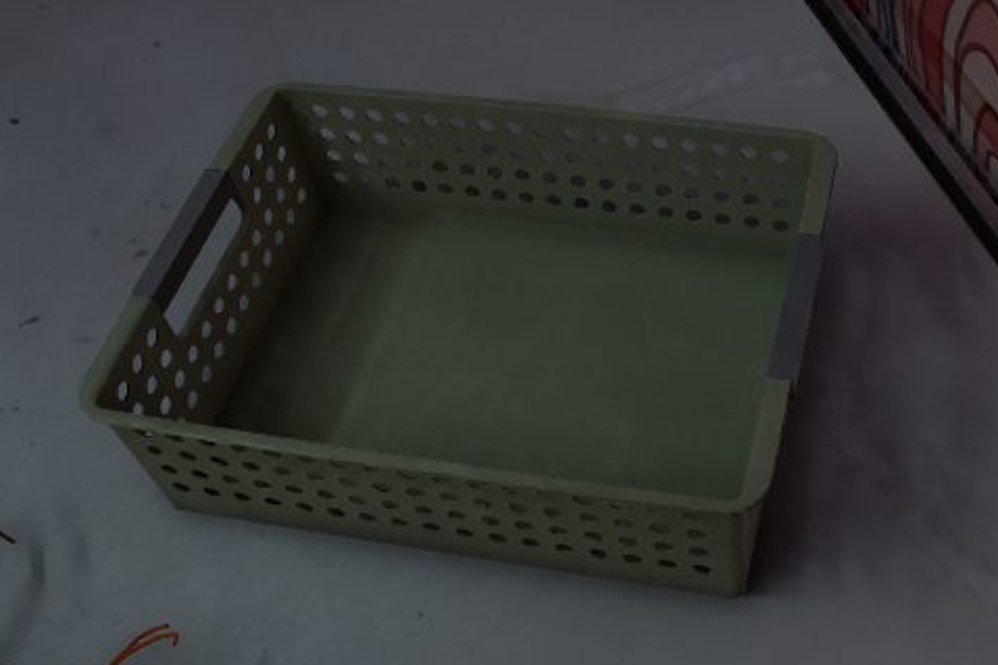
the green basket at (455, 309) physical width	297mm
camera depth of the green basket at (455, 309)	731mm
